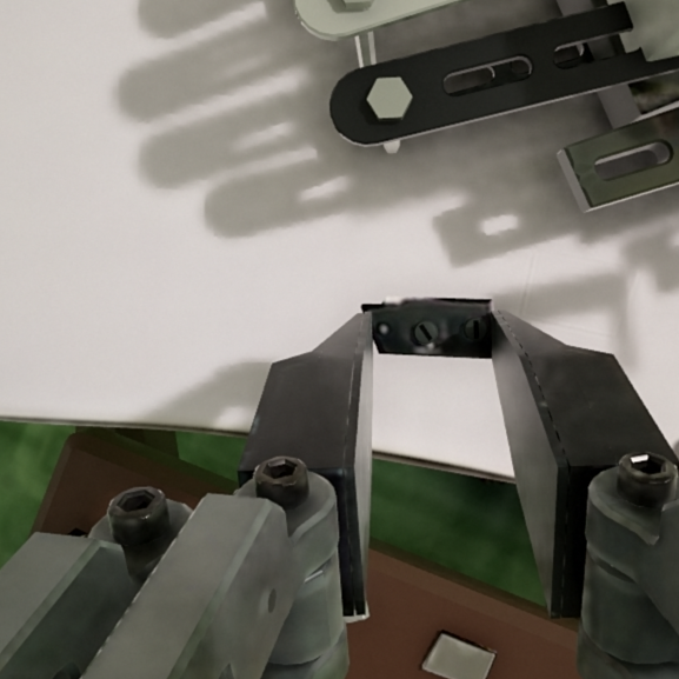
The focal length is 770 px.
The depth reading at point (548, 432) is 3 inches.
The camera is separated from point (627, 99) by 6 inches.
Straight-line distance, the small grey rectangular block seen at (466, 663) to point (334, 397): 9 inches.
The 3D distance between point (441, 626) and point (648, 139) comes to 8 inches.
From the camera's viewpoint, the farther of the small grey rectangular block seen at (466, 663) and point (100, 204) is the small grey rectangular block seen at (466, 663).
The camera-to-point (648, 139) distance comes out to 6 inches.
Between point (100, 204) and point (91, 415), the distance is 2 inches.
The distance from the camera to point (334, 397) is 4 inches.
